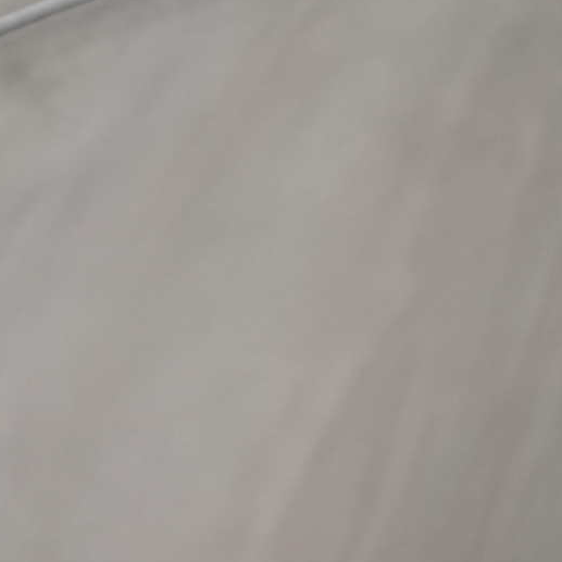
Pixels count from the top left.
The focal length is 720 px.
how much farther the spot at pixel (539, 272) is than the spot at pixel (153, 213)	0.042 m
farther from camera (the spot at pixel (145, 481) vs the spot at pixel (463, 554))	the spot at pixel (463, 554)
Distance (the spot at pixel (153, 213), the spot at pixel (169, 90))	0.033 m
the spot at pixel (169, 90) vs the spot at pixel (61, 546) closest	the spot at pixel (61, 546)
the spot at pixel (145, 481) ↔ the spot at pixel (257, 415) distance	0.033 m
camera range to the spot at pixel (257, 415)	0.180 m
